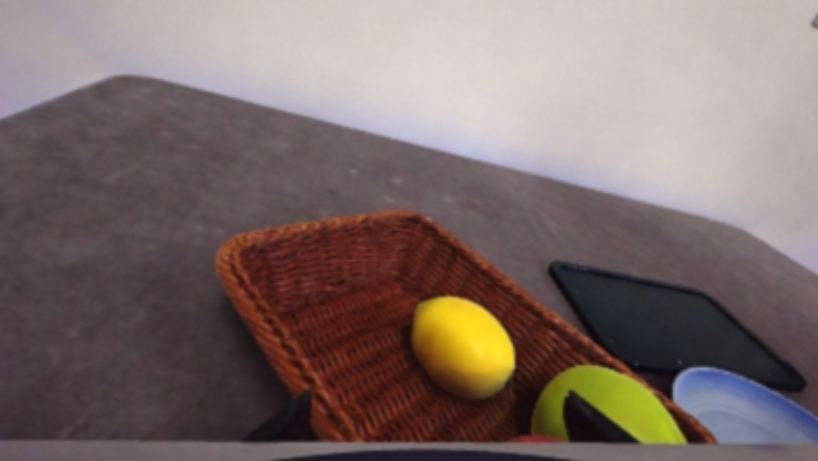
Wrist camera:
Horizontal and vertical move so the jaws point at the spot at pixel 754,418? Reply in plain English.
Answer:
In the plane at right angles to the fingers, the tool must move to align with the spot at pixel 754,418 by 290 mm to the right and 168 mm down.
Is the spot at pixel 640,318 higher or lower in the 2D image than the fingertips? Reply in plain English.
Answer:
The spot at pixel 640,318 is higher in the 2D image.
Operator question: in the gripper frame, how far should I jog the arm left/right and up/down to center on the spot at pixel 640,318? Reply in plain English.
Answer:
In the gripper frame, pointing the fingers straight at the spot at pixel 640,318 calls for a shift of 235 mm to the right and 125 mm down.
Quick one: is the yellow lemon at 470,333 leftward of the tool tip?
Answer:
No
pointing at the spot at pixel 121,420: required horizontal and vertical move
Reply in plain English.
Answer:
The lateral and vertical move bringing the gripper in line with the spot at pixel 121,420 is 163 mm to the left and 55 mm down.
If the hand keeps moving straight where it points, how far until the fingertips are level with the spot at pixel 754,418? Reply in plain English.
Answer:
The gripper's remaining advance to be level with the spot at pixel 754,418 is 205 mm.
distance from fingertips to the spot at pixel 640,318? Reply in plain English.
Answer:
From the end effector fingertips to the spot at pixel 640,318 it is 407 mm.
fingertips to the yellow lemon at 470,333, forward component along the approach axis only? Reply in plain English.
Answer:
To be level with the yellow lemon at 470,333, the gripper must still advance 113 mm.
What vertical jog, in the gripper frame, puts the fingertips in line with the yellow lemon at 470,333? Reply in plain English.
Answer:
The up/down move of the end effector in its own frame that lines it up with the yellow lemon at 470,333 is 34 mm down.
